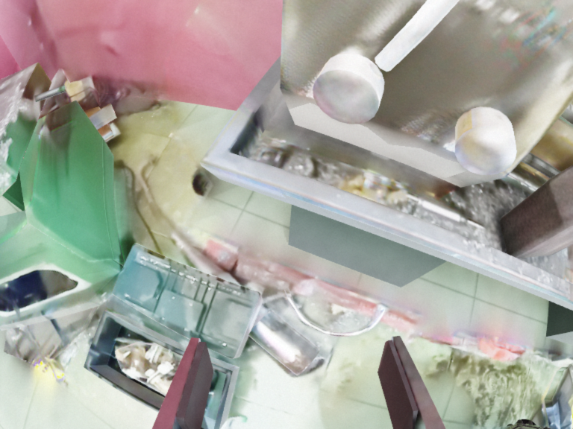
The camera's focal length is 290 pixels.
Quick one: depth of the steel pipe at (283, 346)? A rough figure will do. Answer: The steel pipe at (283, 346) sits about 64 centimeters away.
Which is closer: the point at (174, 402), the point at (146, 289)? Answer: The point at (174, 402) is closer.
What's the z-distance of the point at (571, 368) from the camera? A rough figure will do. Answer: It's about 57 centimeters away.
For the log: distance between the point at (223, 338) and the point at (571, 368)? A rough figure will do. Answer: It comes to 123 centimeters.
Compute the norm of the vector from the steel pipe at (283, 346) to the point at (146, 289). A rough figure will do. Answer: Roughly 37 centimeters.
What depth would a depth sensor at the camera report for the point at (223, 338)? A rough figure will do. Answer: The point at (223, 338) sits about 62 centimeters away.
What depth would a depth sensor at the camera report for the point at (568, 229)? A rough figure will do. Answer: 18 centimeters.
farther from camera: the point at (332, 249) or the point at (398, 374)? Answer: The point at (332, 249) is farther.
